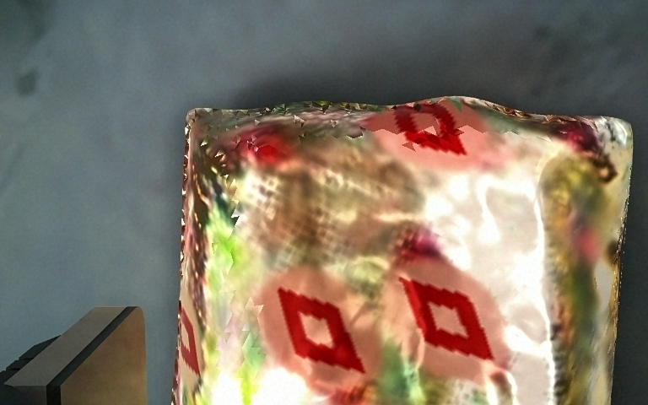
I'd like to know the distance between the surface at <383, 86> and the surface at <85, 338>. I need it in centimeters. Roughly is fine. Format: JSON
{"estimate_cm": 8}

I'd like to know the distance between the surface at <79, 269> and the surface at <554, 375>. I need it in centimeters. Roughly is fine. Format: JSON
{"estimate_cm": 10}

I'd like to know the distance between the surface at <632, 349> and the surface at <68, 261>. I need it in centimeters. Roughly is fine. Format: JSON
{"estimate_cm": 13}

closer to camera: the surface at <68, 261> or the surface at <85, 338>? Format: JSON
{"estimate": "surface at <85, 338>"}

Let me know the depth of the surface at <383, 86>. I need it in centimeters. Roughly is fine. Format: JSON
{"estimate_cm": 15}

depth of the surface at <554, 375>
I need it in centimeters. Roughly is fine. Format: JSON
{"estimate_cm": 12}

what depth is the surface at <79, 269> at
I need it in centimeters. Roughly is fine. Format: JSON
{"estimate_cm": 16}

